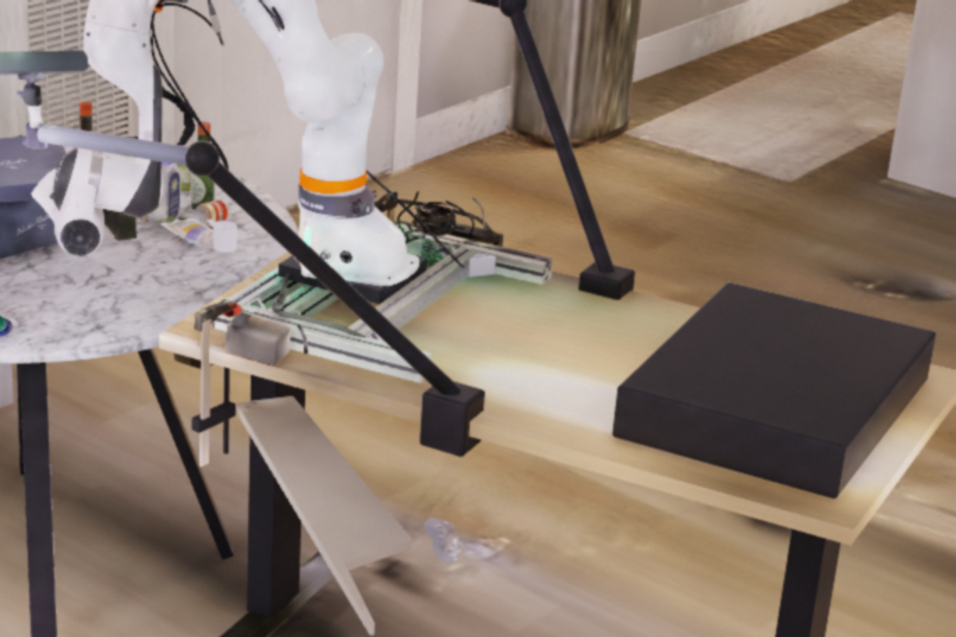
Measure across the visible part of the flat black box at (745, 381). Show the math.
Real size ≈ 39.7 cm
Endpoints: (647, 358), (897, 418)
Size in pixels = √((897 − 647)² + (418 − 358)²) = 257 px
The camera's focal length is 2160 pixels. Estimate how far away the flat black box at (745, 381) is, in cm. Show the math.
Distance from the camera = focal length × real size / size in pixels = 2160 × 39.7 / 257 = 333.7 cm
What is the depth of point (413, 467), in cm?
492.5
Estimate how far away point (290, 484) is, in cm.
360.6
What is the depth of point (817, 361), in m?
3.41
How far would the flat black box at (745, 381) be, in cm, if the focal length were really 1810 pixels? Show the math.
Distance from the camera = focal length × real size / size in pixels = 1810 × 39.7 / 257 = 279.6 cm
